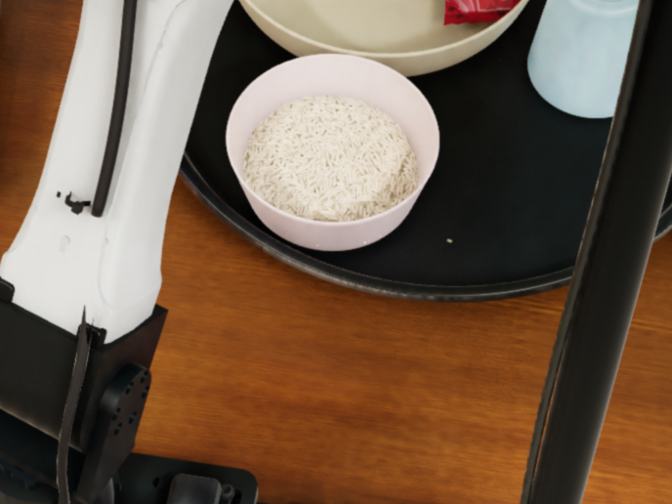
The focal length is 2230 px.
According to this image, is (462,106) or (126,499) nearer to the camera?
(126,499)

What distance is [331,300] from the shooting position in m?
1.249

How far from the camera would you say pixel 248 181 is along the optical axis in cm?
126.2

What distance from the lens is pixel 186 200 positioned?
1.285 metres

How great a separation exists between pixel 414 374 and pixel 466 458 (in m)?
0.058

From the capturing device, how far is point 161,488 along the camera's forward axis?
1131mm

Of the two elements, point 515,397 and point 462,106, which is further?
point 462,106

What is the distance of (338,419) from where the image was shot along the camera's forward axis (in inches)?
47.48

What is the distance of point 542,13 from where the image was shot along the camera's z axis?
1.312 metres

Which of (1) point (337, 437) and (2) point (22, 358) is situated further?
(1) point (337, 437)

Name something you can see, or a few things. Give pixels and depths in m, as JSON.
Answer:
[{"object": "dark bar", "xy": [616, 126], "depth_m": 0.765}, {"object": "pink dish", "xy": [382, 95], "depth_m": 1.288}]

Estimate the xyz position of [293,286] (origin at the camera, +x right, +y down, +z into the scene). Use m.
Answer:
(-0.024, 0.019, 1.253)

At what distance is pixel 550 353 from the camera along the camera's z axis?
1232 millimetres

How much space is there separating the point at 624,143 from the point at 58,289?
0.325m

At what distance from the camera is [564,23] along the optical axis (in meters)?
1.276

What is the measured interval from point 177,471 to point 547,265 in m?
0.257

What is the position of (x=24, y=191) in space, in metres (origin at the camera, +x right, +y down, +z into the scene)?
(-0.179, -0.035, 1.286)

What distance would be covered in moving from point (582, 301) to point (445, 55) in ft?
1.456
